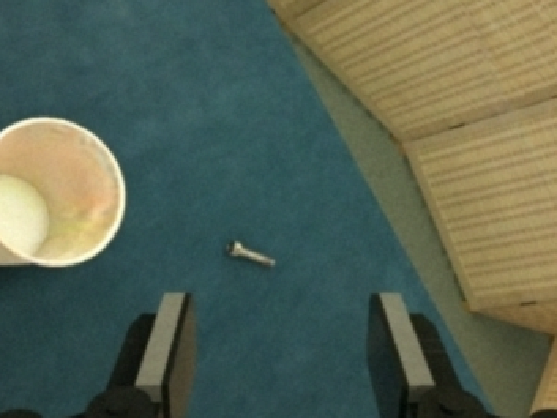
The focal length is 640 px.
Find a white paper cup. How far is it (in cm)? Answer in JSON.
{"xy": [76, 186], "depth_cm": 36.9}
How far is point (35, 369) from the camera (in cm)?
37.9
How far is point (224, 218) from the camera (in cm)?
48.8
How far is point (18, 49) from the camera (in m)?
0.412
